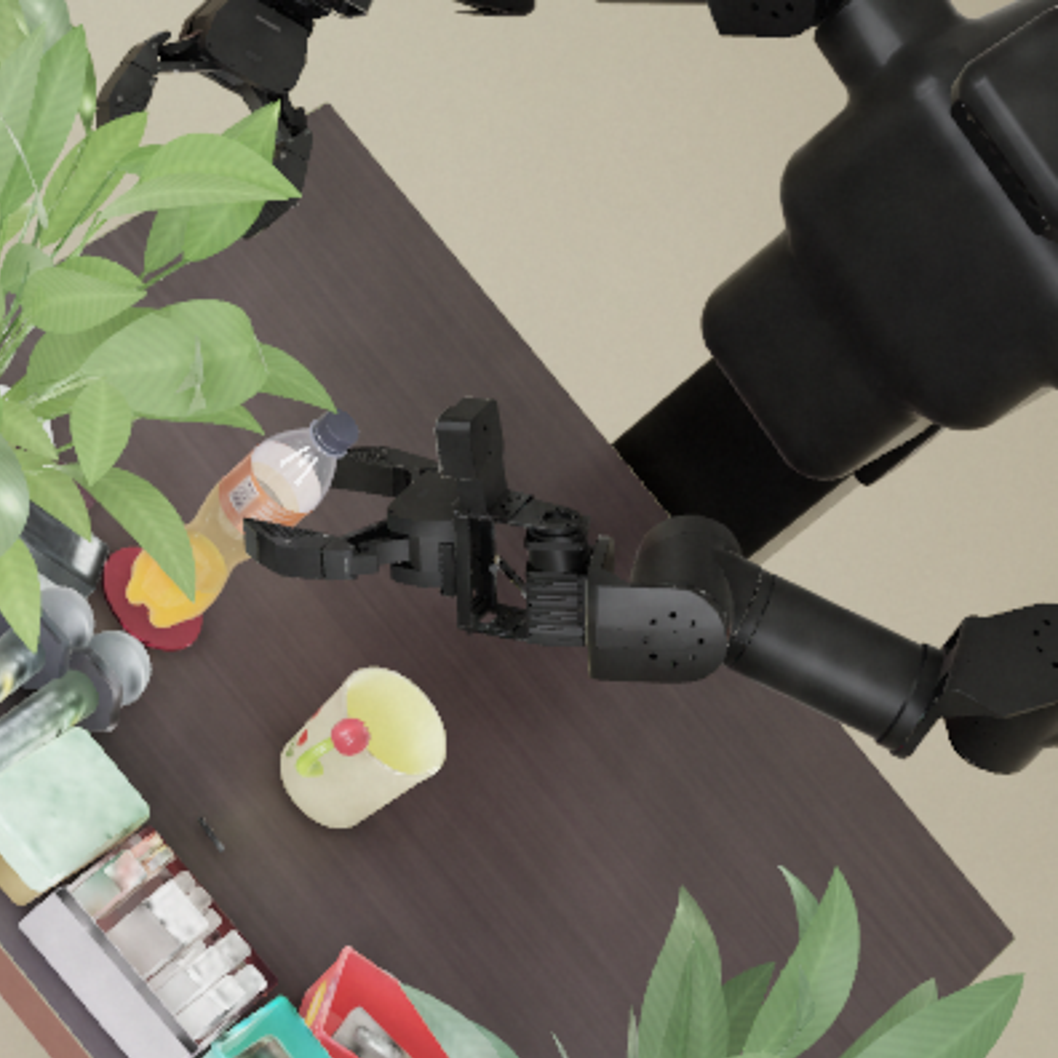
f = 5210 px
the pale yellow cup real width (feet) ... 0.3
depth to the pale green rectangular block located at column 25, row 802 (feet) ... 12.1
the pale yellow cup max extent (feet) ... 0.4
